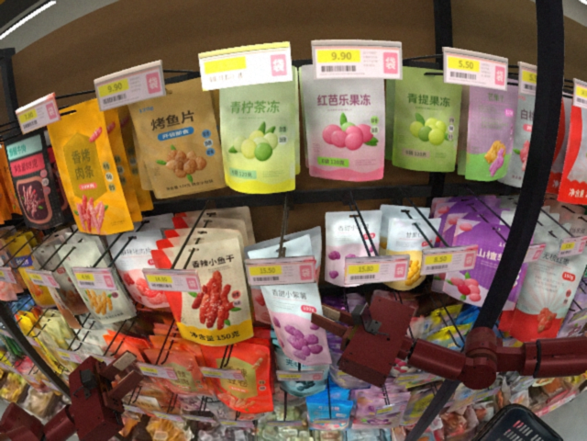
[request] The point at (423, 102) — depth? [inches] Number only.
[reply] 18
[request] The point at (173, 150) further away than the black shopping basket at pixel (534, 422)? (Y/N)
[reply] N
[request] Does the point at (248, 176) lie farther from the camera than the point at (22, 284)? (Y/N)
[reply] N
[request] Find the real distance, not the image one, between the black shopping basket at pixel (534, 422) and the point at (423, 102). [inches] Number only.
[reply] 48
[request] quick check: the point at (248, 261) or the point at (392, 87) closer to cam?
[reply] point at (248, 261)
[request] Could you estimate how far the point at (526, 148) is from the camera? [inches] Number only.
[reply] 18
